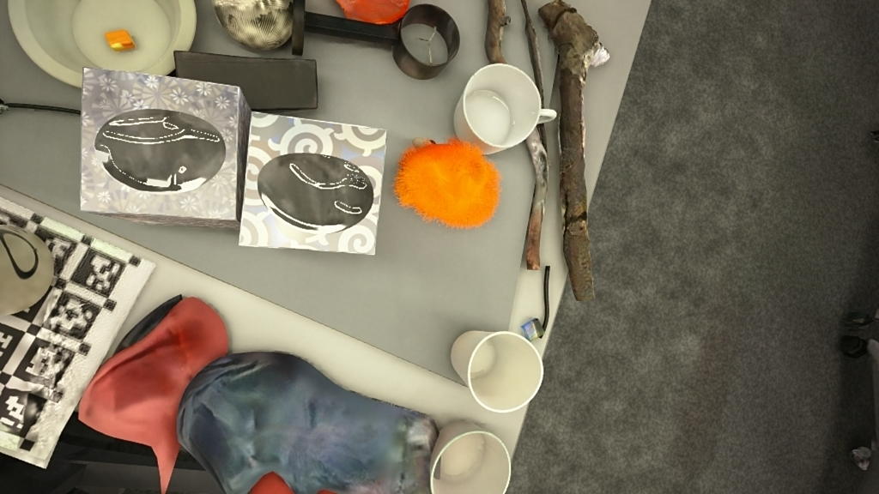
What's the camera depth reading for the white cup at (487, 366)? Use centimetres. 54.0 centimetres
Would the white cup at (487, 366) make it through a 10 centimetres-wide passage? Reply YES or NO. YES
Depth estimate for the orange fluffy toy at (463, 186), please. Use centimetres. 46.2 centimetres
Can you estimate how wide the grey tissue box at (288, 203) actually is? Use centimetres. 10.9 centimetres
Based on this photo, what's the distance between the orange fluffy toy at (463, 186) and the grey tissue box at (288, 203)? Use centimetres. 17.3 centimetres
